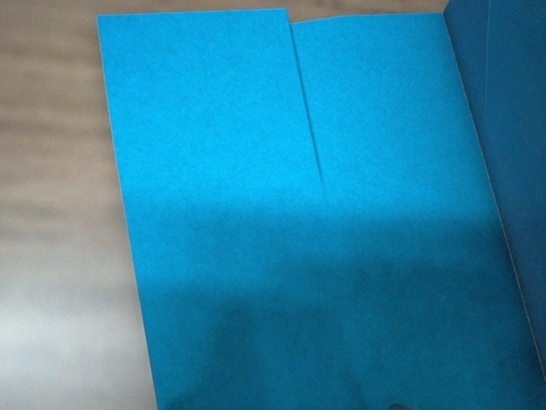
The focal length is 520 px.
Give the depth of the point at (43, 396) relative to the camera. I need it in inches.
6 in
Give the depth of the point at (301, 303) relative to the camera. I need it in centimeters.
18 cm
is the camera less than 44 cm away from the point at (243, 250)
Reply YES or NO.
YES
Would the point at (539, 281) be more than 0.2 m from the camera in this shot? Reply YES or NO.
NO
